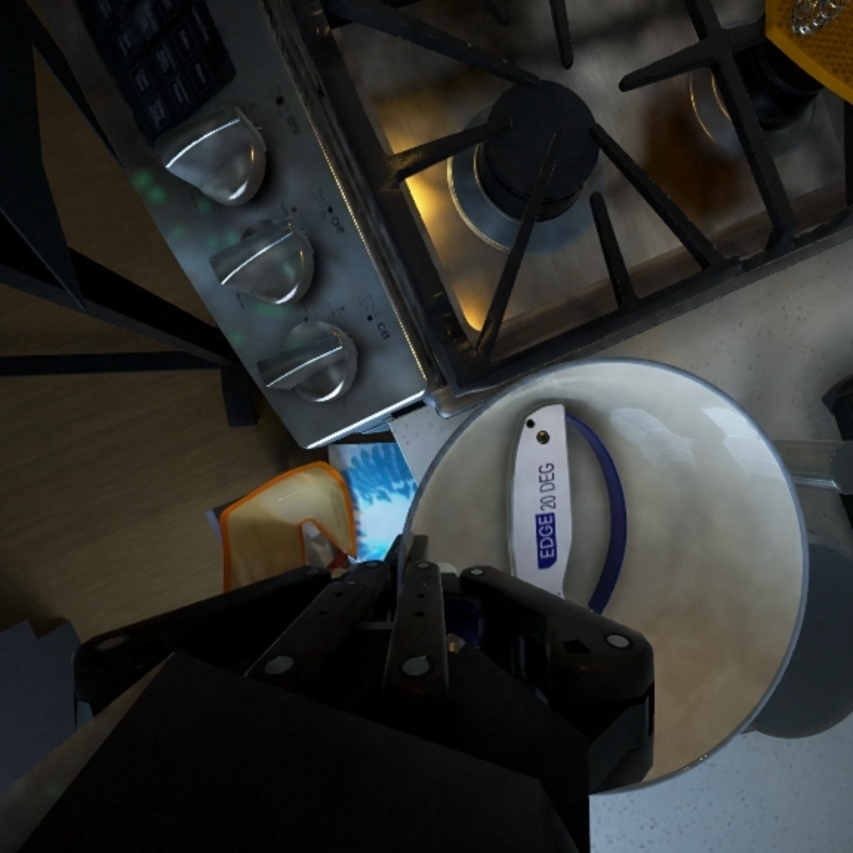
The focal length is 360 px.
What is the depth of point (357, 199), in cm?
24.9
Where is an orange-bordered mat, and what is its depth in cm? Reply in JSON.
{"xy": [273, 530], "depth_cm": 87.1}
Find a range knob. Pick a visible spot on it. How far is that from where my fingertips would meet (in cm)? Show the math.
Where the fingertips would meet: pixel (412, 558), depth: about 16.7 cm
Range knob: pixel (239, 172), depth: about 21.9 cm
Ahead = object depth - fingertip depth = 21.9 - 16.7 = 5.2 cm
Right of the fingertips: about -11.2 cm
Down from the fingertips: about -21.5 cm
Total distance = sqrt(ahead^2 + right^2 + down^2) = sqrt(5.2^2 + (-11.2)^2 + (-21.5)^2) = 24.8 cm
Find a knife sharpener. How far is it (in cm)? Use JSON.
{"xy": [536, 452], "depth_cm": 19.1}
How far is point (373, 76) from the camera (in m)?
0.292
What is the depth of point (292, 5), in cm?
21.2
